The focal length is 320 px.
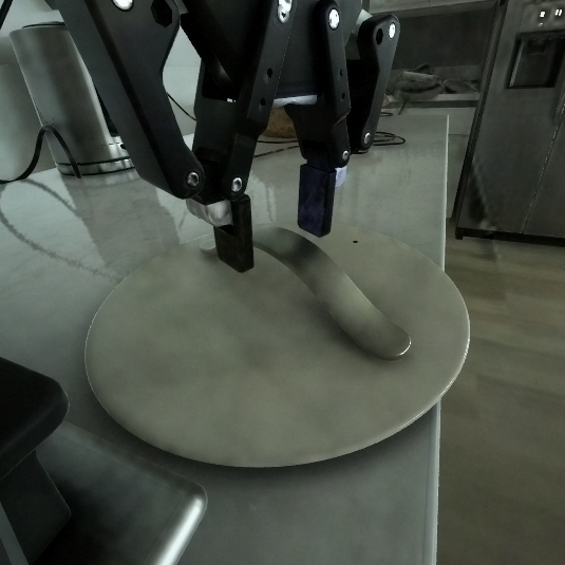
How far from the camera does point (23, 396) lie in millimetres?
88

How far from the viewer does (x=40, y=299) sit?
215 mm

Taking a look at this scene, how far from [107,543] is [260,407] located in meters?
0.056

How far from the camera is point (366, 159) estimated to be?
493mm

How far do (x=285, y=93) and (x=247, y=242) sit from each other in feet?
0.203

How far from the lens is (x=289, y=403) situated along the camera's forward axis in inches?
4.69

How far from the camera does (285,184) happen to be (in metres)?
0.405

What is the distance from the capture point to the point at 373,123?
16.5 cm

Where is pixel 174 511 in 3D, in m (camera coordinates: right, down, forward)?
(-0.032, 0.069, 0.099)

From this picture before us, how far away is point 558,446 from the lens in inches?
39.48

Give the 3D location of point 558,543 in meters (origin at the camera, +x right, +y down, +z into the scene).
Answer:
(0.720, 0.679, 0.803)

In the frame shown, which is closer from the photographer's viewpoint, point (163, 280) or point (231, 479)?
point (231, 479)

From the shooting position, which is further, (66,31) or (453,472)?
(453,472)

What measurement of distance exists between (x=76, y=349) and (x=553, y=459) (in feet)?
4.457

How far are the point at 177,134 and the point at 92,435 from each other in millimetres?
116

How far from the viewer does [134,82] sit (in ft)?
0.285

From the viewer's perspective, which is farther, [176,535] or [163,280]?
[163,280]

